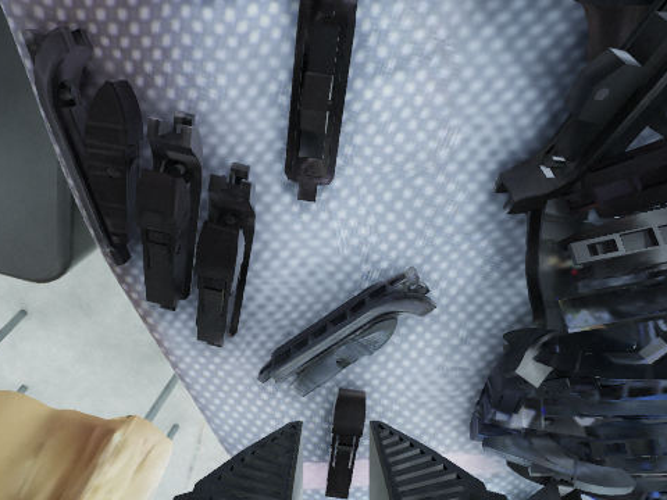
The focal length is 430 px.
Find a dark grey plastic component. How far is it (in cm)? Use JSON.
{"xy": [375, 334], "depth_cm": 16.0}
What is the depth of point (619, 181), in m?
0.12
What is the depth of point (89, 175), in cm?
14.1
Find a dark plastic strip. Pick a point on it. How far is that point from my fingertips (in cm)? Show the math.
Where the fingertips would meet: pixel (336, 460), depth ≈ 14.7 cm
Dark plastic strip: pixel (393, 292), depth ≈ 15.5 cm
Ahead = object depth − fingertip depth = 15.5 − 14.7 = 0.8 cm
Right of the fingertips ≈ 2.1 cm
Down from the fingertips ≈ -5.7 cm
Total distance = √(ahead² + right² + down²) = √(0.8² + 2.1² + (-5.7)²) = 6.1 cm
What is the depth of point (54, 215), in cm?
68.1
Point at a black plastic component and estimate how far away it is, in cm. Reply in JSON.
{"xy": [348, 436], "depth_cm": 18.7}
